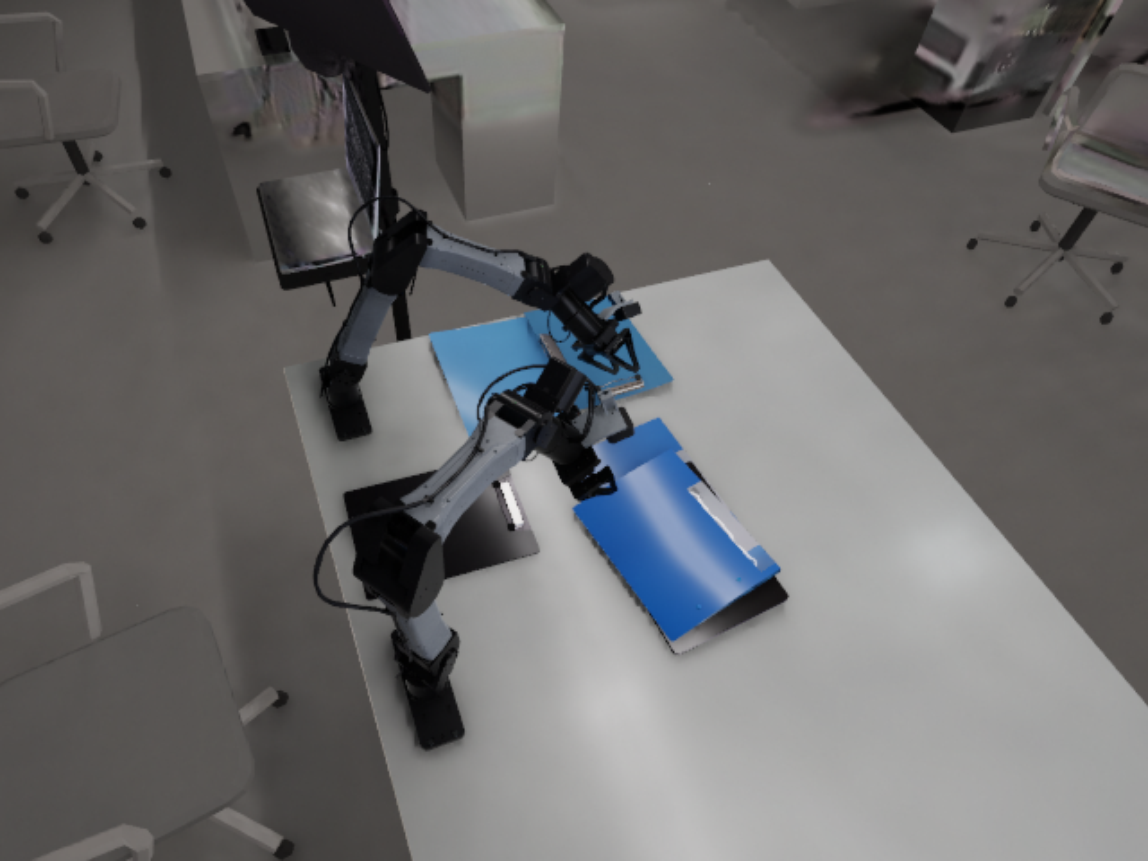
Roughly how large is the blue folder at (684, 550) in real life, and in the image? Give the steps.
Actual size ≈ 30.3 cm
Endpoints: (627, 473), (726, 605)
Size in the image = √((726 - 627)² + (605 - 473)²) = 165 px
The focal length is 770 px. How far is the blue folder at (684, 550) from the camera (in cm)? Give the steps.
Depth = focal length · actual size / size in the image = 770 · 30.3 / 165 = 141.4 cm
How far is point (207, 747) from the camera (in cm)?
144.7
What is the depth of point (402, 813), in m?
1.122
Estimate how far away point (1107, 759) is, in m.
1.202
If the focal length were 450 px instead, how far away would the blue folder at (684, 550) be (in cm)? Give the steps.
Depth = focal length · actual size / size in the image = 450 · 30.3 / 165 = 82.6 cm
